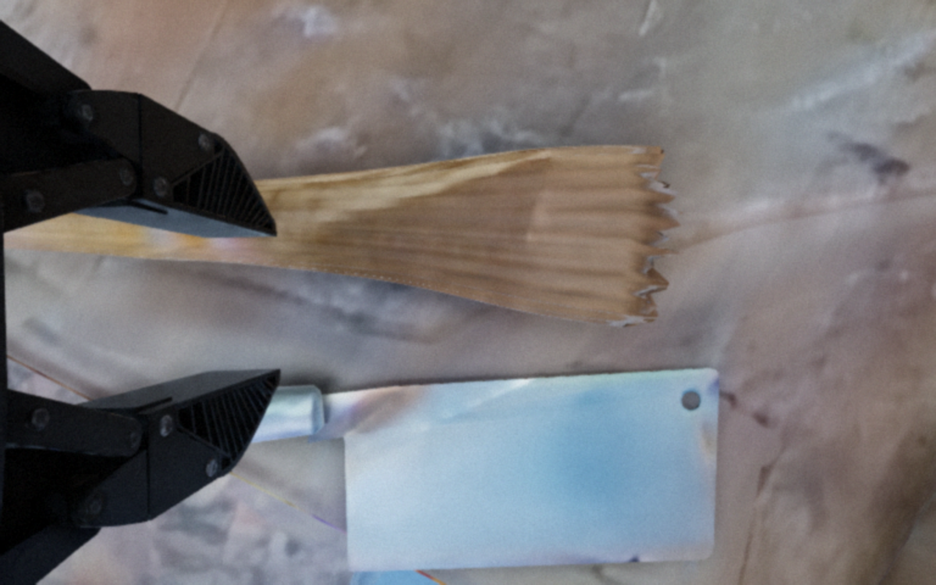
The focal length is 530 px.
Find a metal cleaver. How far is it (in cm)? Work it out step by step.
Location: (443, 441)
Edges: (483, 381), (490, 566)
Size in the image = √((490 - 483)² + (566 - 381)²) = 185 px
Real size ≈ 8.8 cm
Distance from the camera = focal length × real size / size in the image = 530 × 8.8 / 185 = 25.2 cm
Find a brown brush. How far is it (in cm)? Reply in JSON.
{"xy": [556, 212], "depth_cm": 18.7}
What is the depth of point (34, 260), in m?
0.255
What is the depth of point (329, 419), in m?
0.249
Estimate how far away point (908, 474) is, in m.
0.250
